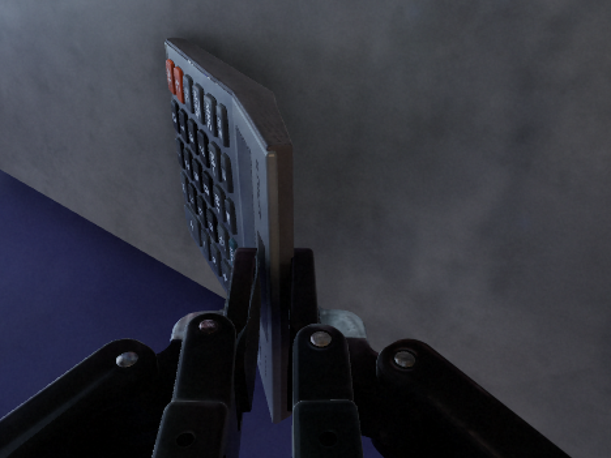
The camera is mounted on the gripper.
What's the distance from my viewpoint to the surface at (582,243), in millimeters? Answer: 205 mm
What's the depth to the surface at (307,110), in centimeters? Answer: 23.8 cm
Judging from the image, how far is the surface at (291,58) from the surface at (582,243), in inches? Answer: 5.3 in
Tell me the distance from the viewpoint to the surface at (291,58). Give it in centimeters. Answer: 23.0 cm
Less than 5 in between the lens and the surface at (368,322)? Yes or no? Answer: no
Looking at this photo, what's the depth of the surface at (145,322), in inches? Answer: 13.6 in
